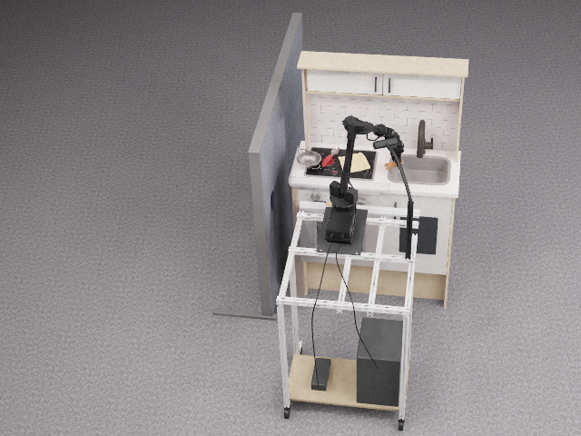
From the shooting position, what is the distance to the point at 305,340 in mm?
4186

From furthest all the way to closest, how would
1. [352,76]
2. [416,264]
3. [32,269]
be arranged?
[32,269] > [416,264] > [352,76]

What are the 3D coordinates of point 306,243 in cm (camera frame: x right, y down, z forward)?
(6.6, 10.8, 416.8)

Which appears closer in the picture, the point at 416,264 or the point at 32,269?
the point at 416,264

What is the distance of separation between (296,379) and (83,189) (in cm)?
171.2

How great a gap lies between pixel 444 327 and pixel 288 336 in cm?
65.6

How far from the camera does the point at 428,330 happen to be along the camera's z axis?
419.9cm

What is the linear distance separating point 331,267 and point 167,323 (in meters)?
0.744

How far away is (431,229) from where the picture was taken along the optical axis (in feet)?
13.144

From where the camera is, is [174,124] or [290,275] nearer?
[290,275]

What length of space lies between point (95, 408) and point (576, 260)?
85.99 inches

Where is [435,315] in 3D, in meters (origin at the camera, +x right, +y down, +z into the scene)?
(0.615, 0.415, 4.260)

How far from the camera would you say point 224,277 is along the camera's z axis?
4492mm

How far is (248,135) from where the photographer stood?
208.68 inches

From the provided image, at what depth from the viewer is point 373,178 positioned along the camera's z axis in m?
3.954

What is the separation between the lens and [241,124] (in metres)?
5.379

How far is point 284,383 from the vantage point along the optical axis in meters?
3.769
